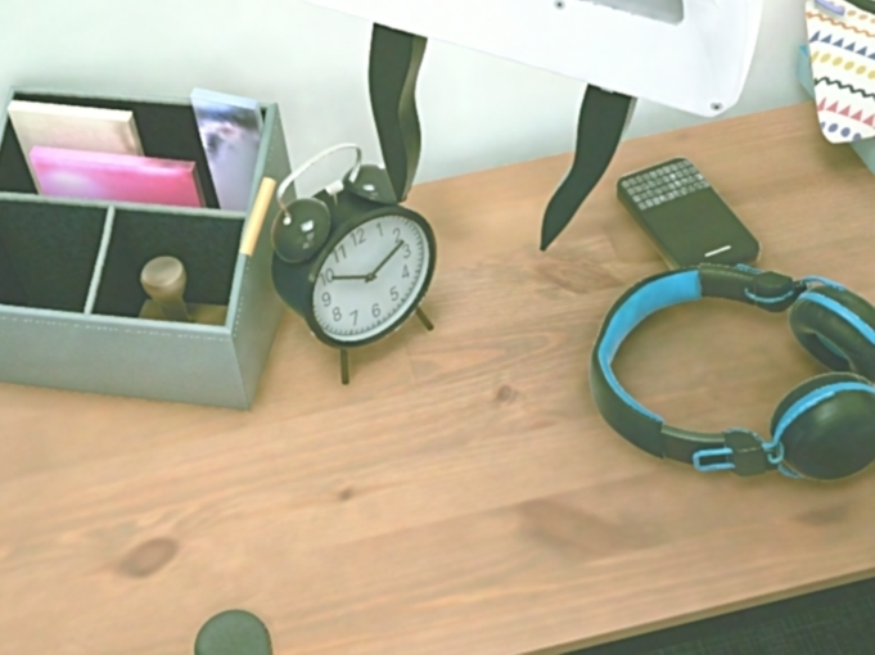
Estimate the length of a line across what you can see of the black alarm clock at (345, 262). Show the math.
Actual span ≈ 9.5 cm
Endpoints: (286, 305), (416, 211)
Apparent span = √((416 - 286)² + (305 - 211)²) = 160 px
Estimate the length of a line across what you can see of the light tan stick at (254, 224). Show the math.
Actual span ≈ 4.7 cm
Endpoints: (245, 252), (270, 178)
Apparent span = √((270 - 245)² + (252 - 178)²) = 78 px
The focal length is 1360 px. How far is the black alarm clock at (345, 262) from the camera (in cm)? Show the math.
Depth = focal length × actual span / apparent span = 1360 × 9.5 / 160 = 80.8 cm
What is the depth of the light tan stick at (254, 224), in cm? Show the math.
Depth = focal length × actual span / apparent span = 1360 × 4.7 / 78 = 81.9 cm
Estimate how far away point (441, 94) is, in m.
0.95
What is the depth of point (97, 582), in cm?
74.8
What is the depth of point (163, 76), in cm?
89.7
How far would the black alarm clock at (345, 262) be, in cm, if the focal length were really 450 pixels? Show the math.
Depth = focal length × actual span / apparent span = 450 × 9.5 / 160 = 26.7 cm
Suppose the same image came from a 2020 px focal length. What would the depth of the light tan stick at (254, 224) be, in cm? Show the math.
Depth = focal length × actual span / apparent span = 2020 × 4.7 / 78 = 121.7 cm
